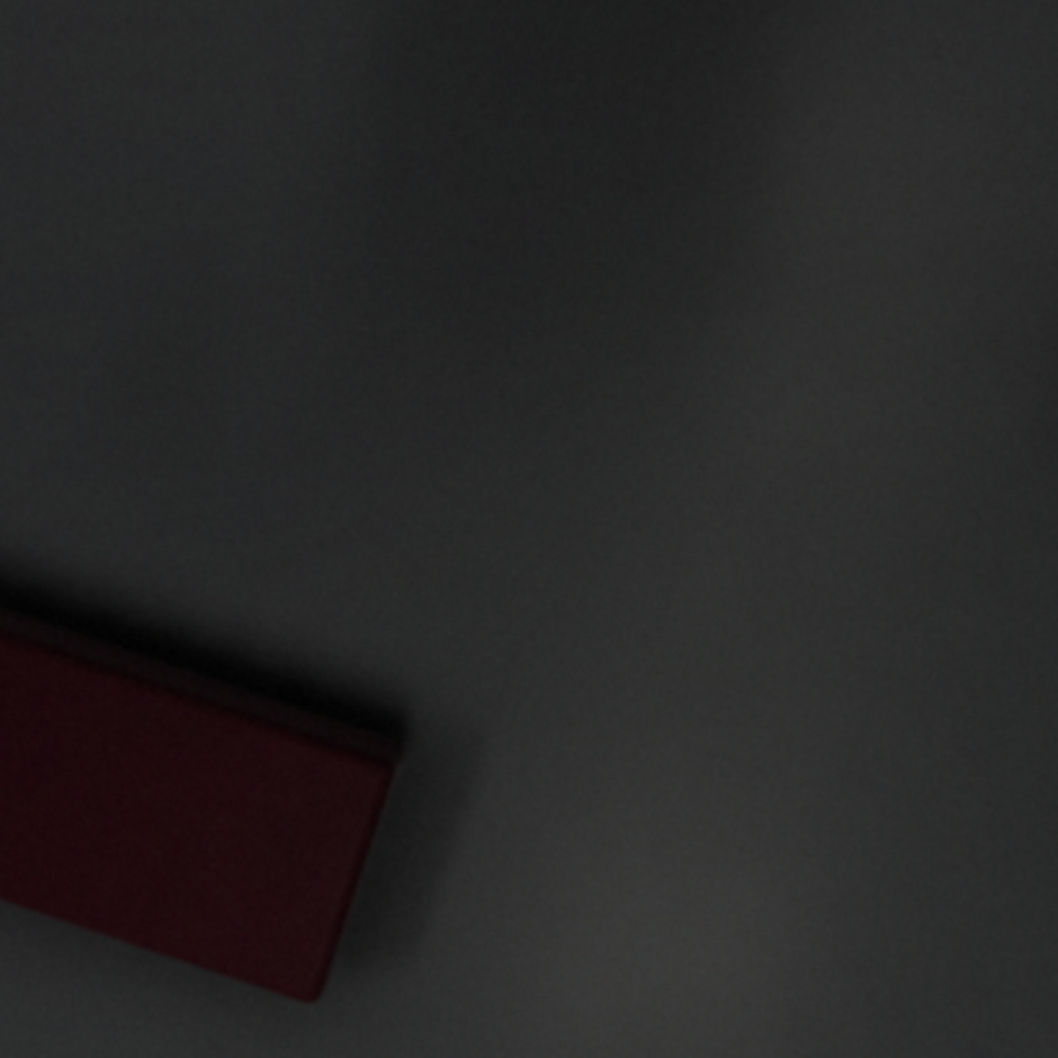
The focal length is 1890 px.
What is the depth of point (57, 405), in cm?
14.1
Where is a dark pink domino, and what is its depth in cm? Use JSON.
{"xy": [140, 788], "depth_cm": 13.7}
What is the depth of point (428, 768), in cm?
14.3
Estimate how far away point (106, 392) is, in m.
0.140
